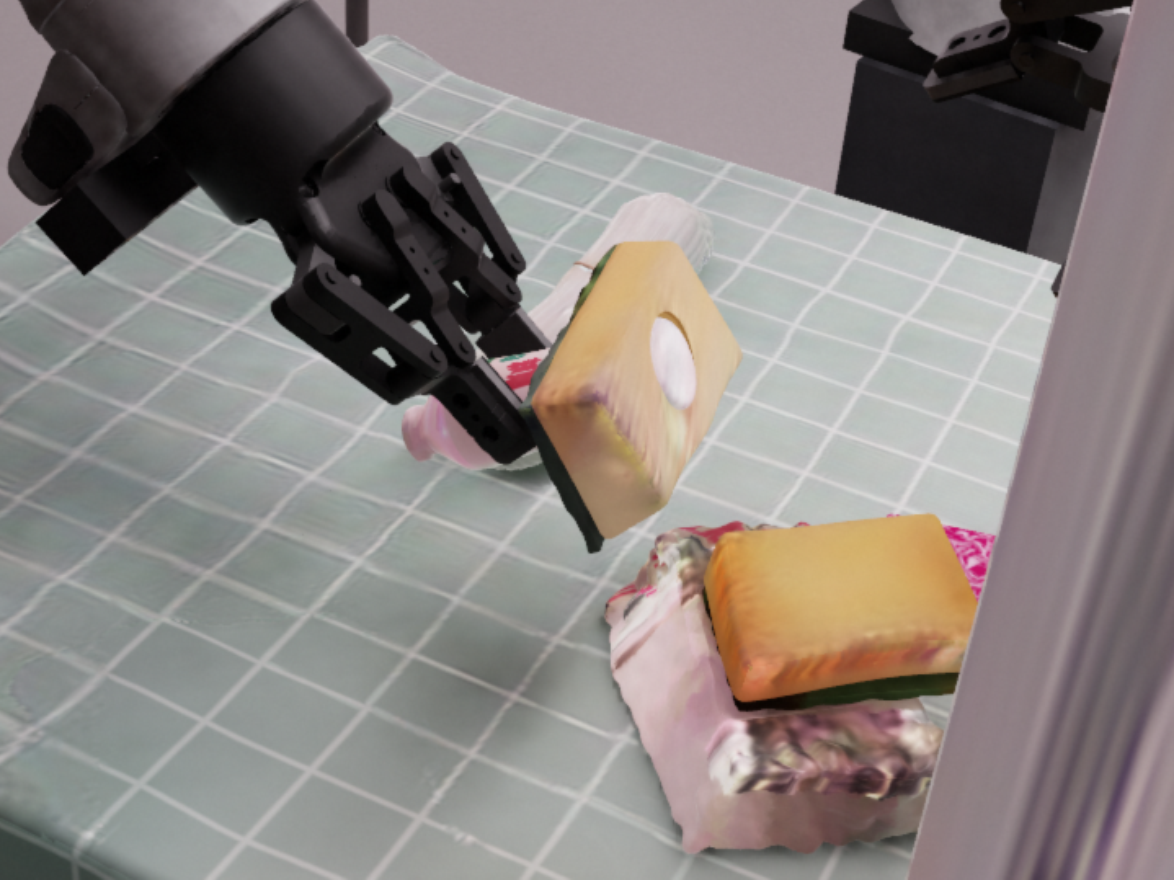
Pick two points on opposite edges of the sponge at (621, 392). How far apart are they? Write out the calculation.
True span ≈ 6.8 cm
Opposite edges: (548, 351), (703, 438)
Span in pixels = √((703 − 548)² + (438 − 351)²) = 178 px
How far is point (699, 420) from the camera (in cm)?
70.7
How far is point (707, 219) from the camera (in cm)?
101.2
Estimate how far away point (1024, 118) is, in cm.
121.4
